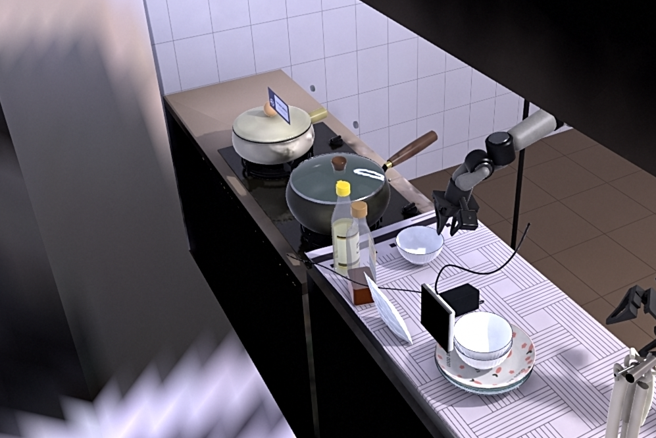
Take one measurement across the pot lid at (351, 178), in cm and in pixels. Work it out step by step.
Actual span ≈ 24.9 cm
Opposite edges: (290, 178), (385, 178)
Span in pixels = 385 - 290 = 95 px
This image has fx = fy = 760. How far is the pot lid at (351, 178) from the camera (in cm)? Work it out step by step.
Depth = focal length · actual span / span in pixels = 760 · 24.9 / 95 = 199.2 cm
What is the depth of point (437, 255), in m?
1.816
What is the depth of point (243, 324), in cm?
266.7
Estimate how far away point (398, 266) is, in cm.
183.0
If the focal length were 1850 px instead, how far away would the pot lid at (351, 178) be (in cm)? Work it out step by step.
Depth = focal length · actual span / span in pixels = 1850 · 24.9 / 95 = 484.9 cm
